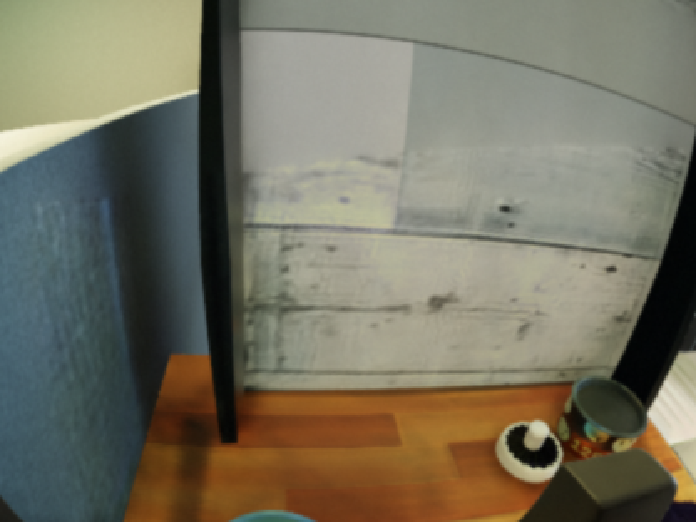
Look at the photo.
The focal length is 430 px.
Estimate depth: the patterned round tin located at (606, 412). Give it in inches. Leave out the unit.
10.0

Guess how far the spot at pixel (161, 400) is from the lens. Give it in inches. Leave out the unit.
10.2

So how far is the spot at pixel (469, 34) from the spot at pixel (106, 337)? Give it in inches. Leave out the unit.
9.5

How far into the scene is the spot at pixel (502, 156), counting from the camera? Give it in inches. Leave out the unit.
9.3

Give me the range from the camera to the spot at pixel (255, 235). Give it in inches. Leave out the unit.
9.2

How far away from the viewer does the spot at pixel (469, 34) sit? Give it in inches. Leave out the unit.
8.0

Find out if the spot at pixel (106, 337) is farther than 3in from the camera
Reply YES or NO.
YES.

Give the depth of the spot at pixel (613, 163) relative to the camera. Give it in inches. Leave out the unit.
9.7

